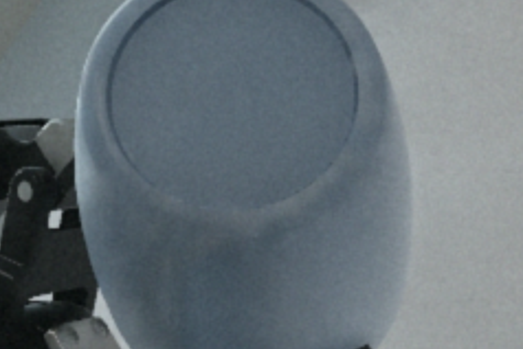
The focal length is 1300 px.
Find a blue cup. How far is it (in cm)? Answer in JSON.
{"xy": [218, 170], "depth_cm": 22.6}
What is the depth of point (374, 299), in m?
0.28
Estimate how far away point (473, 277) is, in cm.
52.4
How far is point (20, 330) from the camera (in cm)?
33.5
